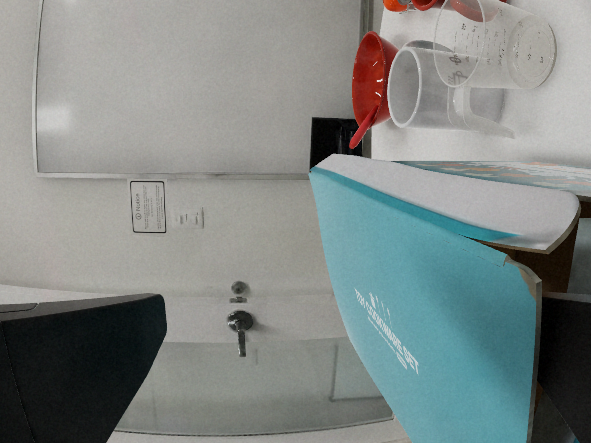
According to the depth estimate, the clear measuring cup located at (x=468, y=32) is 0.30 m from the camera.
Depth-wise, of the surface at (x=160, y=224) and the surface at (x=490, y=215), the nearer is the surface at (x=490, y=215).
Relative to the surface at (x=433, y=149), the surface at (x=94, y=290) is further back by 0.95 m.
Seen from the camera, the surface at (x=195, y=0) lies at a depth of 1.19 m.
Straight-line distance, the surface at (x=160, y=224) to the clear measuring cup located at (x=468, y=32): 1.30 m.
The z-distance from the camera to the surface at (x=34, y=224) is 1.34 m.
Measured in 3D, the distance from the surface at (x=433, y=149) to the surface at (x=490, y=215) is 0.44 m.
